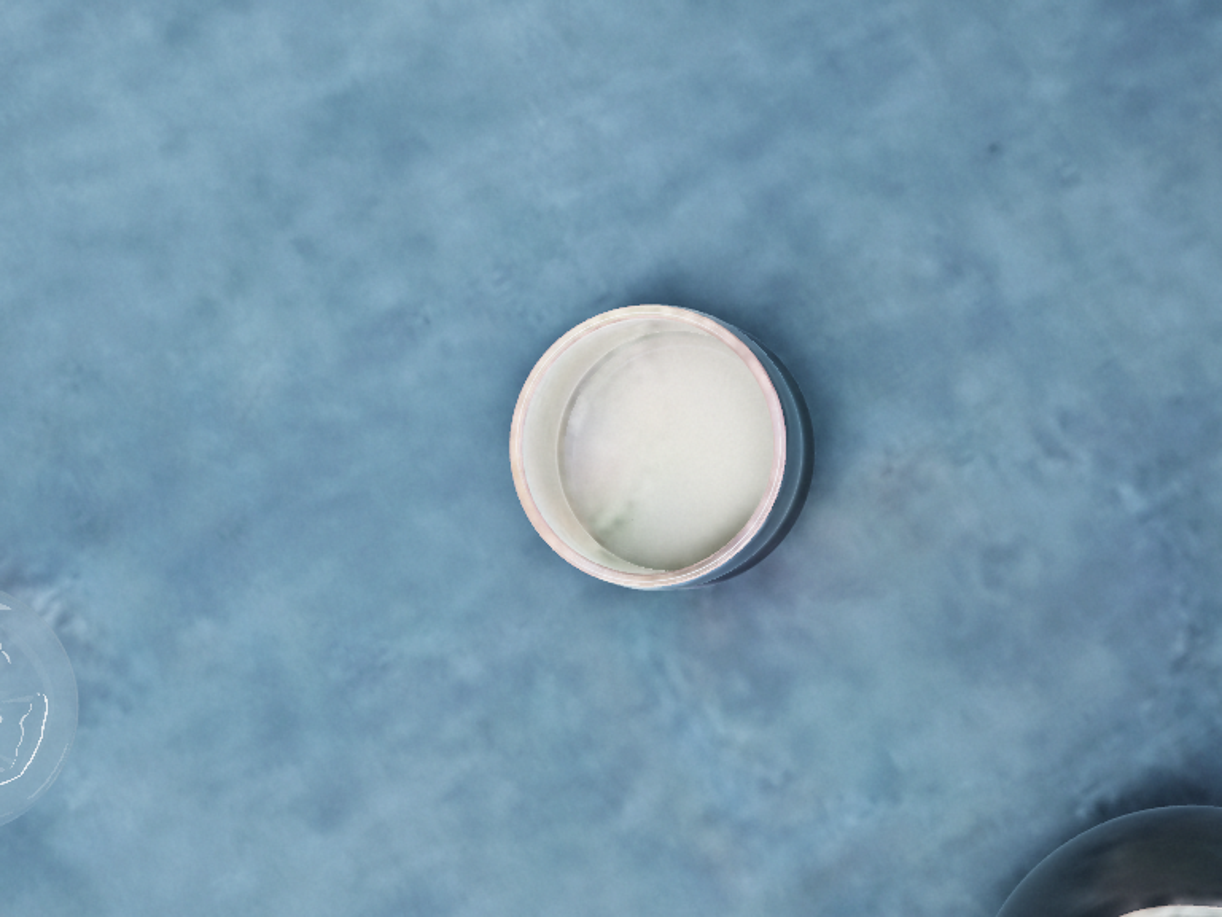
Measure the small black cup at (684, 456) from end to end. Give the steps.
True span ≈ 6.5 cm
Opposite edges: (517, 401), (808, 498)
Apparent span = √((808 - 517)² + (498 - 401)²) = 307 px
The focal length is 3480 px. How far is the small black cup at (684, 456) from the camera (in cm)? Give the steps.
Depth = focal length × true span / apparent span = 3480 × 6.5 / 307 = 73.7 cm
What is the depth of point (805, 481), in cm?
71.3
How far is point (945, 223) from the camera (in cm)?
71.8
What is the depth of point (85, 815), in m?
0.752
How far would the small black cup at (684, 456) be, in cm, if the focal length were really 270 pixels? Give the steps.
Depth = focal length × true span / apparent span = 270 × 6.5 / 307 = 5.7 cm
